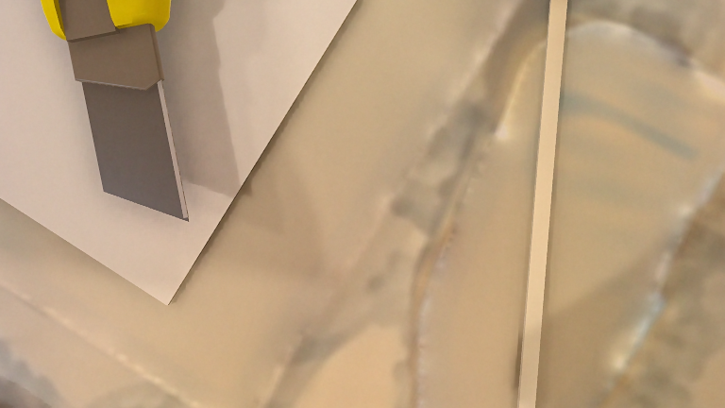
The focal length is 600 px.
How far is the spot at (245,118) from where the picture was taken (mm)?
143

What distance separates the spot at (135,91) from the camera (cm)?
13.1

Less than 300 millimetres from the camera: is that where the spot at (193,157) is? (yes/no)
yes

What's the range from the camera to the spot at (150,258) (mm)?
145

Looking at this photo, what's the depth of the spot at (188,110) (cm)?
14.3

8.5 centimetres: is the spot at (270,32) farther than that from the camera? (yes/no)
yes

